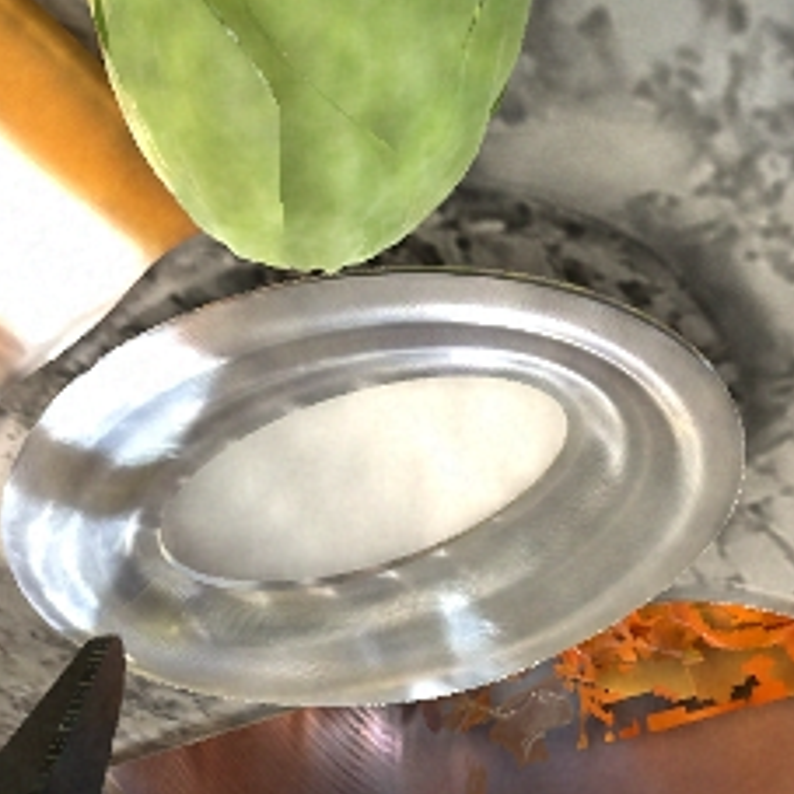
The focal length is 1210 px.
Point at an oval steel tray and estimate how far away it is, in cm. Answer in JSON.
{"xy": [369, 561], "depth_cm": 33.7}
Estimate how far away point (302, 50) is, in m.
0.168
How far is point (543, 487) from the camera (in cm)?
30.4
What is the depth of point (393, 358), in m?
0.282
